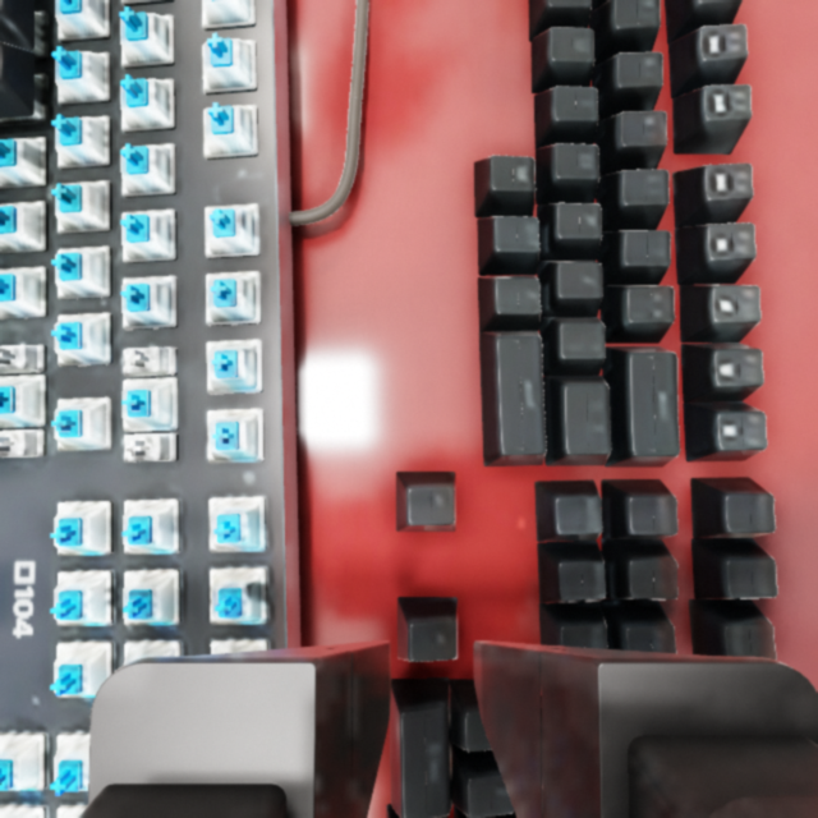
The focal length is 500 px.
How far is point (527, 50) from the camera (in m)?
0.162
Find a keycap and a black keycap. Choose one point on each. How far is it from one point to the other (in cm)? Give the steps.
Keycap: at (433, 623), depth ~ 14.3 cm
Black keycap: at (561, 511), depth ~ 14.5 cm
Offset across the image ~ 4.8 cm
Depth offset = 14.5 - 14.3 = 0.2 cm
Distance = sqrt(offset across the image**2 + depth offset**2) = sqrt(4.8**2 + 0.2**2) = 4.8 cm
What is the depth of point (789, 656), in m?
0.151
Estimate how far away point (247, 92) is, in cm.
14.3
